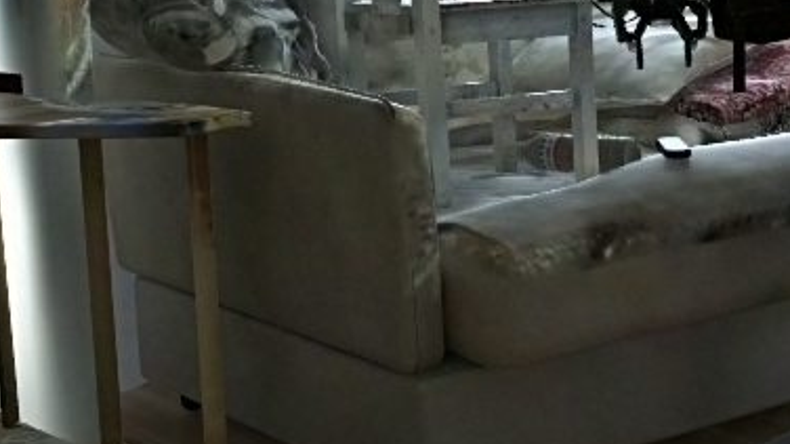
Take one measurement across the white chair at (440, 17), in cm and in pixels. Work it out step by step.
Actual size ≈ 38.0 cm
Edge pixels: (338, 26), (592, 5)
Apparent size = √((592 - 338)² + (26 - 5)²) = 255 px
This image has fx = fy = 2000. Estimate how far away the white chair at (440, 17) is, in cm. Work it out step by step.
Depth = focal length · actual size / apparent size = 2000 · 38.0 / 255 = 298.0 cm
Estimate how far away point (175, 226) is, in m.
3.063
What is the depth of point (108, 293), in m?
2.832
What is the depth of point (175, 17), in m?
2.749
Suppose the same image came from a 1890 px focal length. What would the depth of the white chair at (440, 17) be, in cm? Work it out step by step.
Depth = focal length · actual size / apparent size = 1890 · 38.0 / 255 = 281.6 cm
